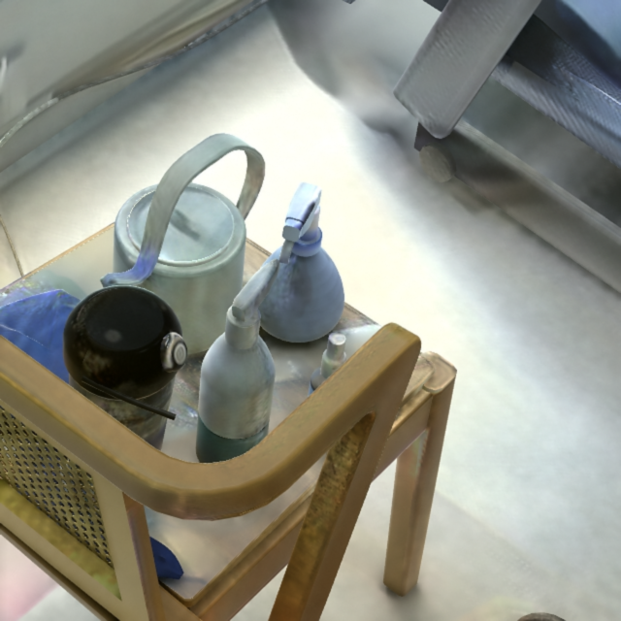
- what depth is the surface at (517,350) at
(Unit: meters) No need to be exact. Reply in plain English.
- The depth is 2.5 metres.
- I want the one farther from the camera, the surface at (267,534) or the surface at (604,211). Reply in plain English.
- The surface at (604,211), I'd say.
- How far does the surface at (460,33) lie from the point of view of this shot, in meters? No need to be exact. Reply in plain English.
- Somewhere near 2.4 metres.
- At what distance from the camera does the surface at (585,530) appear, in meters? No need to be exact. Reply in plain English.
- 2.3 metres from the camera.
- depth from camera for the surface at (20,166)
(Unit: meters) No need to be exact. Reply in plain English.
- It's about 2.6 metres away.
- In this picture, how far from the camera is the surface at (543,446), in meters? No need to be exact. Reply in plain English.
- Looks like 2.4 metres.
